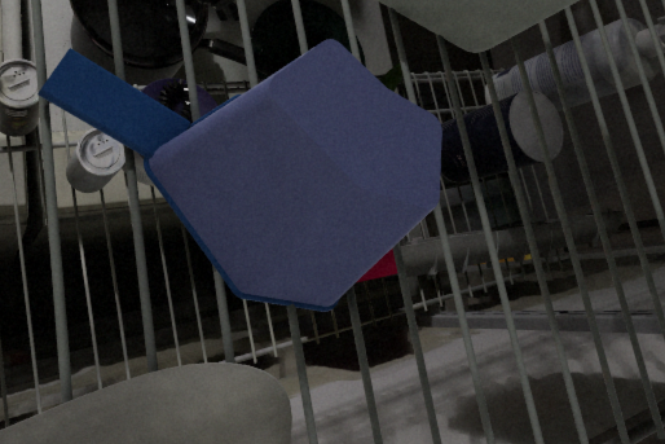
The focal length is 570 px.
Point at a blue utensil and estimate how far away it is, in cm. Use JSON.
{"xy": [325, 143], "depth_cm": 16.6}
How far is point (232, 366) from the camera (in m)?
0.178
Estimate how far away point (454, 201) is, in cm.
217.2
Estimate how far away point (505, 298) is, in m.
0.243
